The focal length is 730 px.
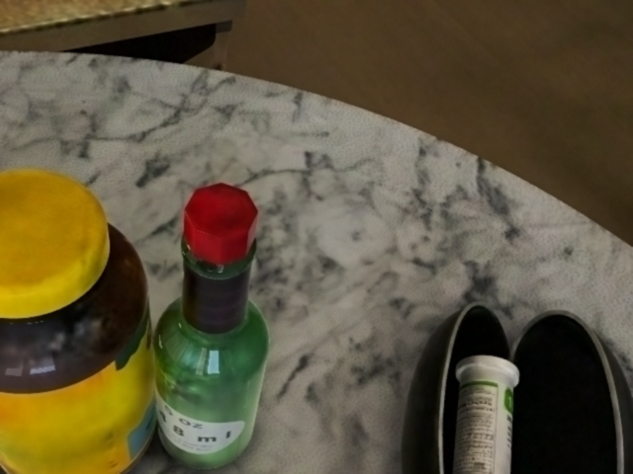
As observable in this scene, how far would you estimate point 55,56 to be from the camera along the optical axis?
0.532 m

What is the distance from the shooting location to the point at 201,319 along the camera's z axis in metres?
0.271

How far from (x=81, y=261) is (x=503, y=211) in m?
0.336

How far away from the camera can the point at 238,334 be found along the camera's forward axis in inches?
11.34

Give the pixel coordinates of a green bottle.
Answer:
(231,361)

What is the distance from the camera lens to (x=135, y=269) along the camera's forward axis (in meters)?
0.280

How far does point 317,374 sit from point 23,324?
0.194 meters

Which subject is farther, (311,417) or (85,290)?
(311,417)

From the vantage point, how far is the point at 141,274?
11.10 inches

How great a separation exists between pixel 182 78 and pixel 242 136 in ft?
0.237

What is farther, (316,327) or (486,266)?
(486,266)

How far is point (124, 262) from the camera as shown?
0.905 ft

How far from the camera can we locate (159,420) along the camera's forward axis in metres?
0.344

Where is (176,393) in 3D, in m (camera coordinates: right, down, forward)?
(-0.058, 0.065, 0.301)

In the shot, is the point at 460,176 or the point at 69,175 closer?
the point at 69,175

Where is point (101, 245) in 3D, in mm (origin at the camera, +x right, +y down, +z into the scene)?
(-73, 3, 247)

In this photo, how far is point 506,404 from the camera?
1.233 ft

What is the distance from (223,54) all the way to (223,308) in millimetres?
625

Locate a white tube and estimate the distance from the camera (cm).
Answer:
(478, 417), 36.9 cm
